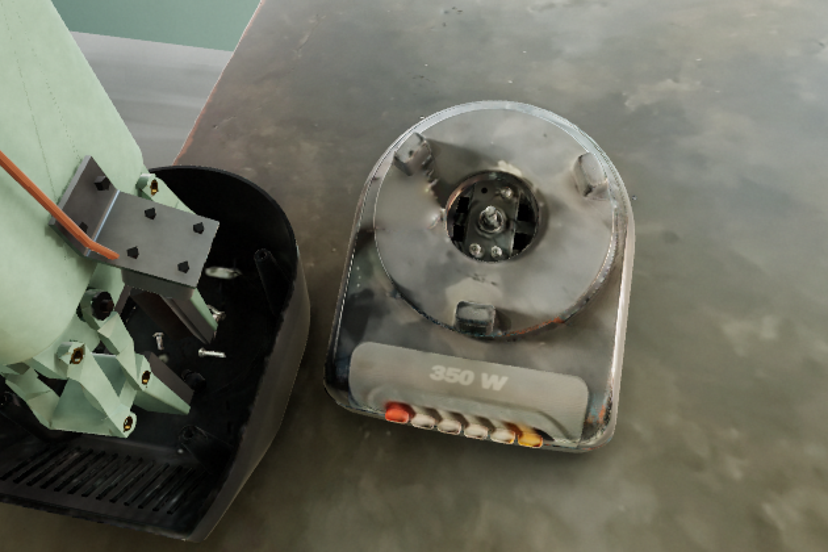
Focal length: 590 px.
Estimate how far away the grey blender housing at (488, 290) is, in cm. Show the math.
Real size ~ 16.2 cm
Edges: (462, 436), (522, 104)
Size in pixels = sqrt((522 - 462)**2 + (436 - 104)**2) = 337 px
Depth = focal length * real size / size in pixels = 590 * 16.2 / 337 = 28.4 cm
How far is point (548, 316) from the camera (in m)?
0.26
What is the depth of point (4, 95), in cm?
15.4
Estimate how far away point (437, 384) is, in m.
0.27
